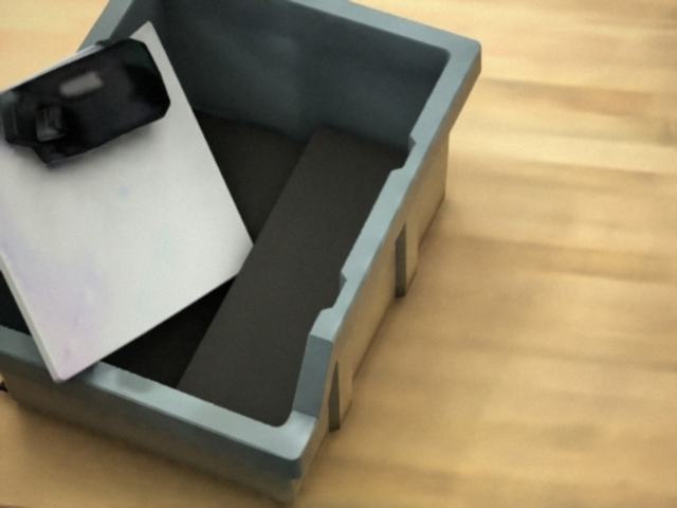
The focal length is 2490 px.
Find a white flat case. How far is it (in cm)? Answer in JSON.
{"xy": [86, 179], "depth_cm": 179.0}
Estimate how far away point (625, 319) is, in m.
1.89
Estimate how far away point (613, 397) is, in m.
1.85
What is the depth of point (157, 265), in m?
1.82
